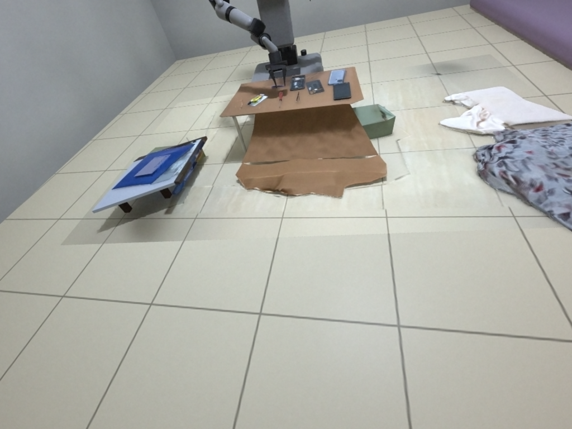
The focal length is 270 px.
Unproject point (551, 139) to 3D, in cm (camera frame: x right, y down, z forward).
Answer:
(101.5, -28.6, 103.1)

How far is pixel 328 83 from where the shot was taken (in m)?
1.300

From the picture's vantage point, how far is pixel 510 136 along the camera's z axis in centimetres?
113.2

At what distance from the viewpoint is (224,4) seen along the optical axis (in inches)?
48.38

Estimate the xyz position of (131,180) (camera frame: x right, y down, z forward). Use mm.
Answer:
(-736, -164, 1282)

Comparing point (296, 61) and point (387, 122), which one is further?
point (296, 61)

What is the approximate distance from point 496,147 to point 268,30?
131.1 cm

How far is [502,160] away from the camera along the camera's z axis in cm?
100.5

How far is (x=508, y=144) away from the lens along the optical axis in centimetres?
107.0

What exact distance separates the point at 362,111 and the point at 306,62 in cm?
64.2

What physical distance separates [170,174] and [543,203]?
145.5cm

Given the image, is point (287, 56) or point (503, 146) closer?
point (503, 146)

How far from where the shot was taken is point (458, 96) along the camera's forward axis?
1.435 meters

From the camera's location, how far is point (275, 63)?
122.5cm

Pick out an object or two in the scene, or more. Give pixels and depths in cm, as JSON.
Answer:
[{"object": "white cloth", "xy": [504, 101], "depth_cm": 131.1}, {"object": "flat blue rectangle", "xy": [151, 165], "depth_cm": 131.6}]

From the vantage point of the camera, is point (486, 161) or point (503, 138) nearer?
point (486, 161)

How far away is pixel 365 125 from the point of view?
1306mm

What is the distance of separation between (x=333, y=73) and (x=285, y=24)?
0.457 m
